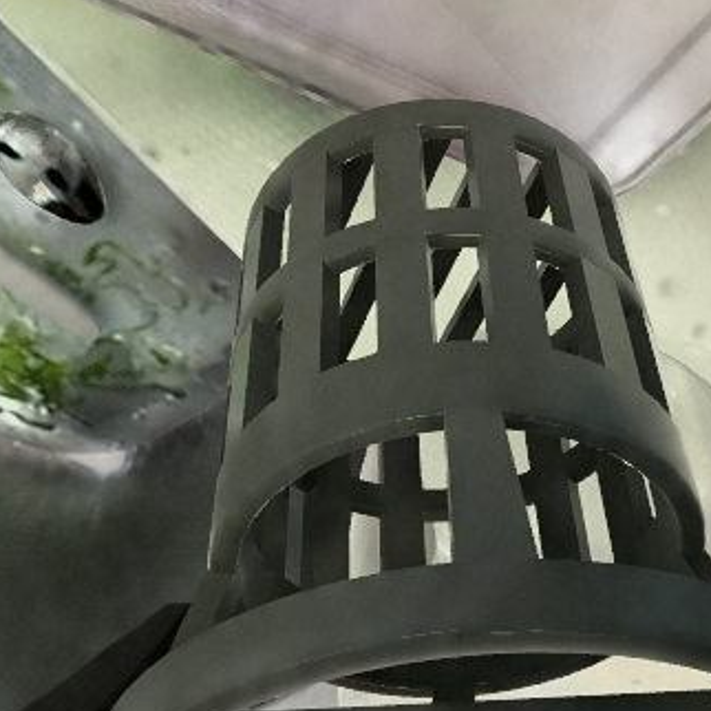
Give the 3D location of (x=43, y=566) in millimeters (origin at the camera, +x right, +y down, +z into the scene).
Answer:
(-126, 86, 477)

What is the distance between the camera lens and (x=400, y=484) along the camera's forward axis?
0.137 m

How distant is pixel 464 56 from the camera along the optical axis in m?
0.171

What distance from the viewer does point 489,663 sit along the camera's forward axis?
0.393 feet

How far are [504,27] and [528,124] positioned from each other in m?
0.051

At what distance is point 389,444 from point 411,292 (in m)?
0.045

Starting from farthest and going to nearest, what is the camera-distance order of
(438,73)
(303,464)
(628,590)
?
1. (438,73)
2. (303,464)
3. (628,590)

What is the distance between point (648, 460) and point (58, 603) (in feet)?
1.321

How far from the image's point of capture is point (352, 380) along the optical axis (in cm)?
9.3

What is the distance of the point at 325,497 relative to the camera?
5.11 inches

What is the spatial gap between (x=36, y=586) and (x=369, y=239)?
1.311 feet

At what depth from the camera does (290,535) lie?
15.32 inches

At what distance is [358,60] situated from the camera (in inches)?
6.87

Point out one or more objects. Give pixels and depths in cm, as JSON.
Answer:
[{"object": "grey sink strainer basket", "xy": [535, 612], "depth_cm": 6.8}]

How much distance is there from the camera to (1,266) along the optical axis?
44.0cm

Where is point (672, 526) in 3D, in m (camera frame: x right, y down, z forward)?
(0.030, 0.016, 0.104)

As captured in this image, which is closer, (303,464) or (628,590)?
(628,590)
